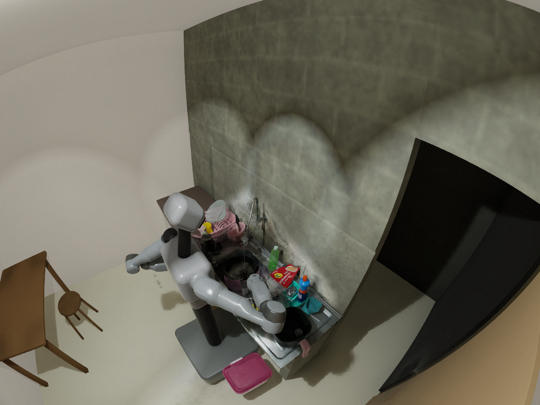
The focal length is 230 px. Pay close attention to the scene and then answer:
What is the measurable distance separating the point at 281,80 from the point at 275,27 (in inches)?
12.39

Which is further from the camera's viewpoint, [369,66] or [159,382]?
[159,382]

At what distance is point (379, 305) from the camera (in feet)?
7.498

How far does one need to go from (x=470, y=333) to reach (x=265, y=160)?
1.631 metres

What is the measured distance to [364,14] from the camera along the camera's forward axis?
64.7cm

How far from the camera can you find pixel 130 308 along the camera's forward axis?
2.106m

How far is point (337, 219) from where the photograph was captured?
1.183 m

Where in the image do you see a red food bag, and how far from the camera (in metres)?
(280, 273), 1.620 metres

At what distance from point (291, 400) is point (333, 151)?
198.3 centimetres

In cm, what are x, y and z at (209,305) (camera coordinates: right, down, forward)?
(-39.1, 65.8, 136.1)

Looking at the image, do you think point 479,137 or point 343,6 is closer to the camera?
point 479,137

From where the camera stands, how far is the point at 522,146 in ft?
1.304

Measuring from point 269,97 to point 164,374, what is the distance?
2.412m

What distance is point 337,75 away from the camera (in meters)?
0.875

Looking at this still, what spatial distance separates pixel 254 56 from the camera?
1224 mm

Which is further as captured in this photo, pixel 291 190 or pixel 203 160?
pixel 203 160

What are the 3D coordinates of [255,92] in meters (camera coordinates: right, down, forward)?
(-0.091, -0.688, 1.345)

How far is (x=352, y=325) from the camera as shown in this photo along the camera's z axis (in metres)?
2.107

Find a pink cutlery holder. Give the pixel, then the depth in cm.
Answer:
(232,229), 192.0 cm

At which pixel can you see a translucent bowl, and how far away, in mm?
(213, 213), 1994 mm

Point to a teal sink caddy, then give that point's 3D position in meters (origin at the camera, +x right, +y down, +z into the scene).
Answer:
(312,305), at (0.286, 0.692, 1.450)
